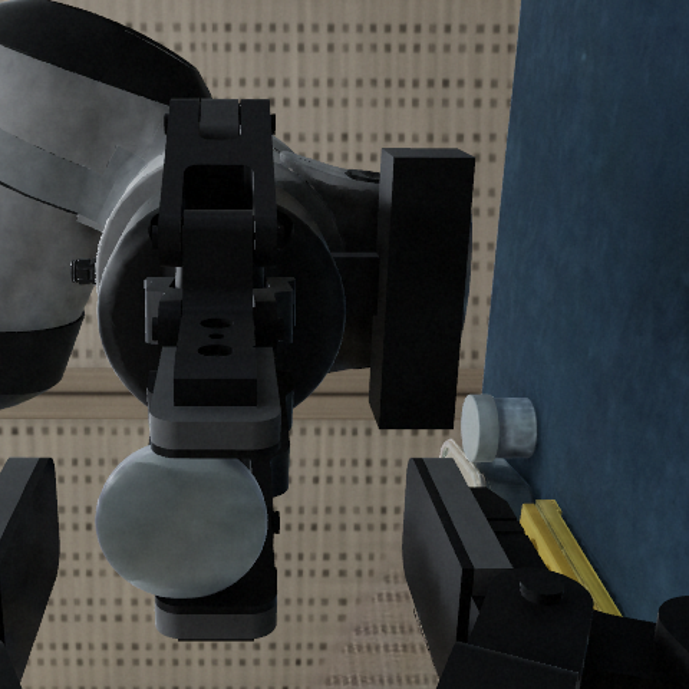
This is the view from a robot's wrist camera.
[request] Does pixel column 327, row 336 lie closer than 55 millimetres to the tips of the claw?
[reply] Nope.
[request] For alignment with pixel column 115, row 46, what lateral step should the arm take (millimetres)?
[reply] 45 millimetres left.
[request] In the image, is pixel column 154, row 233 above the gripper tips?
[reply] Yep.
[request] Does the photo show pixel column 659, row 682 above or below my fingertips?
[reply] Below.
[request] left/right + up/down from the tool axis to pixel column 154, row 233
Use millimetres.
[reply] 16 millimetres left, 38 millimetres up.
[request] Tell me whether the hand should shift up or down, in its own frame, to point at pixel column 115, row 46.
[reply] Up.
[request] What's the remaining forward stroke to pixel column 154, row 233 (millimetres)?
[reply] Approx. 49 millimetres.
